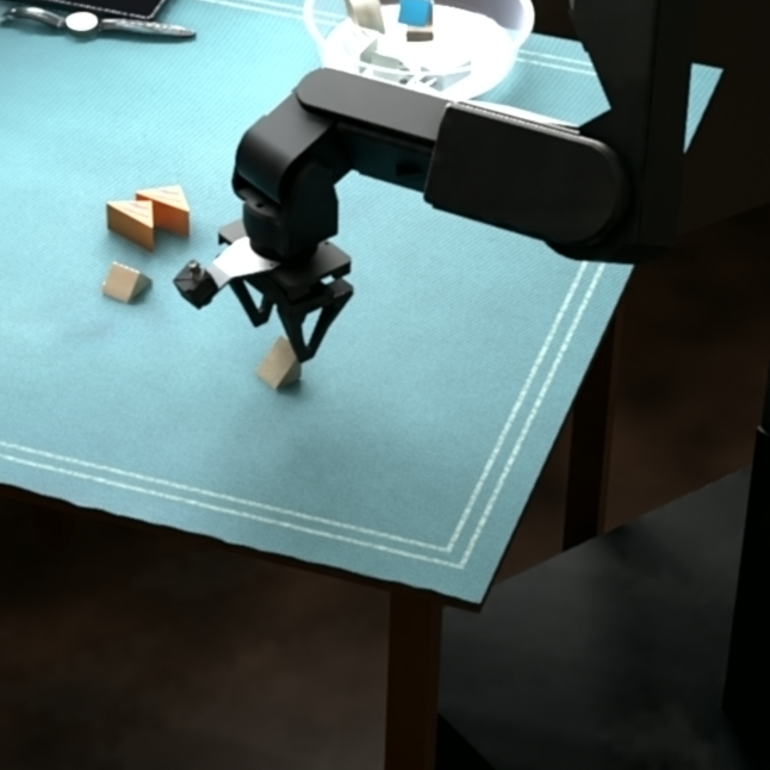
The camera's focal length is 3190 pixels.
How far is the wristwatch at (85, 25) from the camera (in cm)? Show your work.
True size ≈ 19.2 cm
Edges: (0, 16), (192, 37)
Size in pixels = √((192 − 0)² + (37 − 16)²) = 193 px
Distance = focal length × true size ÷ size in pixels = 3190 × 19.2 ÷ 193 = 317.3 cm
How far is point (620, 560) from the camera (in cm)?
322.9
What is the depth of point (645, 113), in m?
2.364
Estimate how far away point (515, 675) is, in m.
3.100
